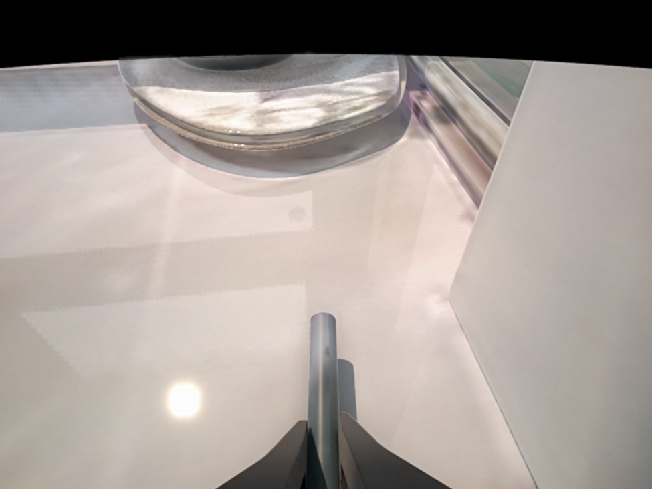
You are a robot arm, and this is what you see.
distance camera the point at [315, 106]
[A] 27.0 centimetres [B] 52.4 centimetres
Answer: [A]
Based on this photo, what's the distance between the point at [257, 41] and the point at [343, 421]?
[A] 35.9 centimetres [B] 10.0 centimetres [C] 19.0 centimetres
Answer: [B]
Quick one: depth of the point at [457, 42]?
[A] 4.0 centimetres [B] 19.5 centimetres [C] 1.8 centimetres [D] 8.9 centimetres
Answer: [C]
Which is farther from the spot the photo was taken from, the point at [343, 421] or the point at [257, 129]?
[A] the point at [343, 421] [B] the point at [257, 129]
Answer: [B]
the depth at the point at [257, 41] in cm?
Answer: 1.8 centimetres
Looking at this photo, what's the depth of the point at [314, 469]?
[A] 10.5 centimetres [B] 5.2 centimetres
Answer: [A]
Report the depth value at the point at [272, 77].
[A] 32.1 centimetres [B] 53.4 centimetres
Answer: [A]
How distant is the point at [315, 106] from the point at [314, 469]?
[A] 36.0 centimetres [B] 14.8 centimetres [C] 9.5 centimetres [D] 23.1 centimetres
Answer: [D]
